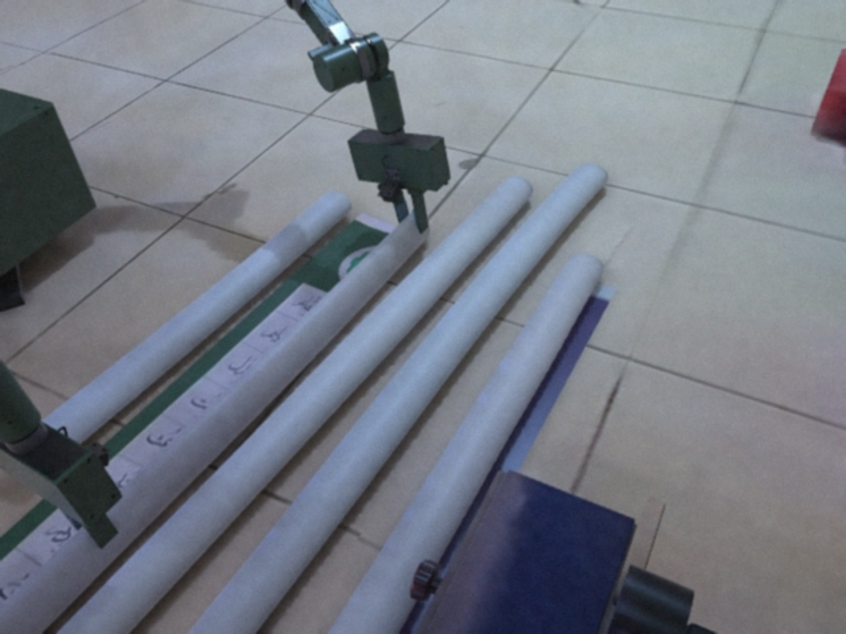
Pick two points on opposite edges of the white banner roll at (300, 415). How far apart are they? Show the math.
Real size ≈ 5.6 cm
Edge pixels: (285, 400), (316, 430)
Size in the image = √((316 − 285)² + (430 − 400)²) = 43 px
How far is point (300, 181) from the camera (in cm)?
137.1
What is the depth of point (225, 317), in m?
1.081
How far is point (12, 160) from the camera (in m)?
1.069
